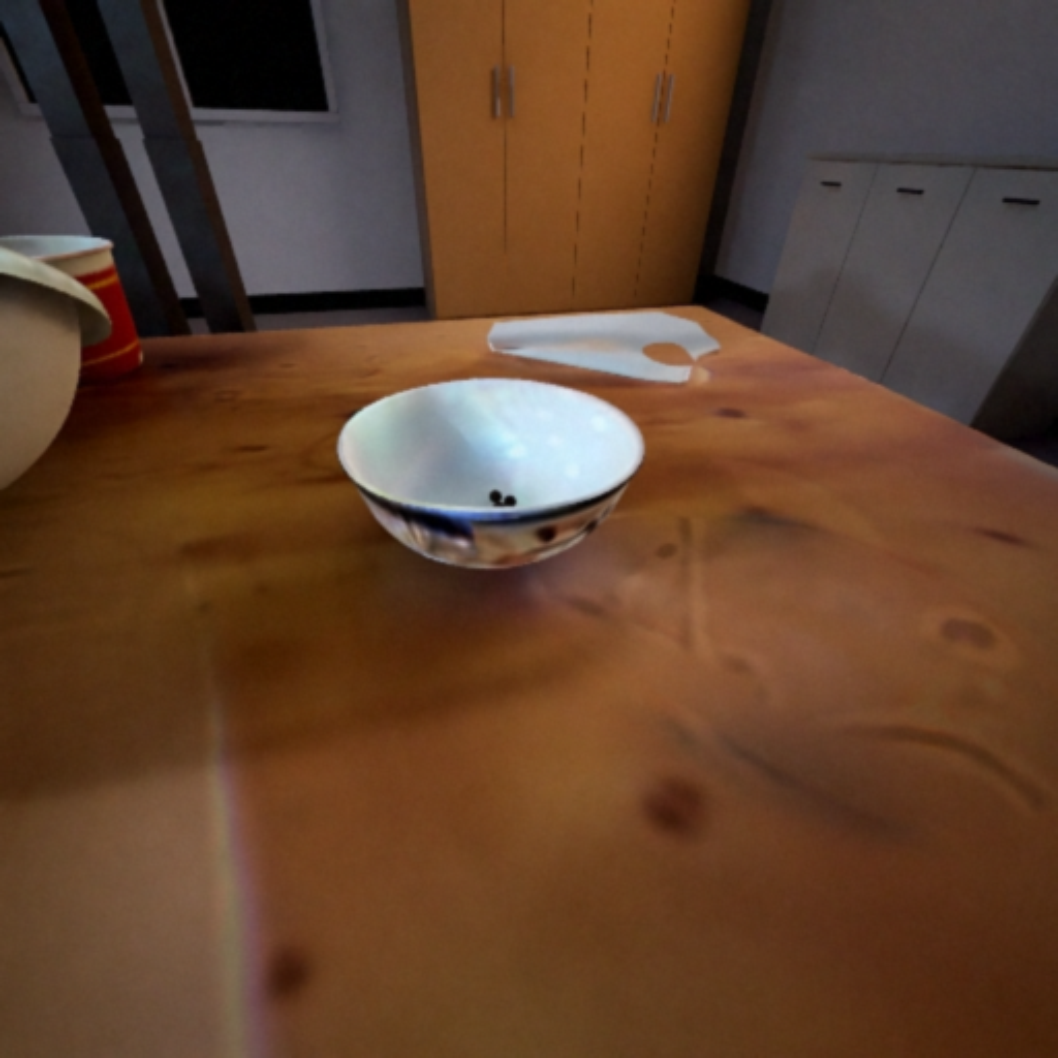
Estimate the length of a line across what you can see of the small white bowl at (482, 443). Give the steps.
Actual span ≈ 9.7 cm
Opposite edges: (345, 473), (635, 473)
Span in the image = 635 - 345 = 290 px
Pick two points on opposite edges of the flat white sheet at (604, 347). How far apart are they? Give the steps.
Actual span ≈ 18.5 cm
Opposite edges: (491, 347), (721, 347)
Span in the image = 721 - 491 = 230 px
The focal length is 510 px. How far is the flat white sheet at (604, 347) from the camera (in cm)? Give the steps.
Distance from the camera = focal length × actual span / span in the image = 510 × 18.5 / 230 = 41.0 cm
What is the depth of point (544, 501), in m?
0.218
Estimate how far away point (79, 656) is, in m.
0.162
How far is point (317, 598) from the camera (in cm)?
18.4
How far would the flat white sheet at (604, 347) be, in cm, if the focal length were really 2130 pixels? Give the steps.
Distance from the camera = focal length × actual span / span in the image = 2130 × 18.5 / 230 = 171.3 cm
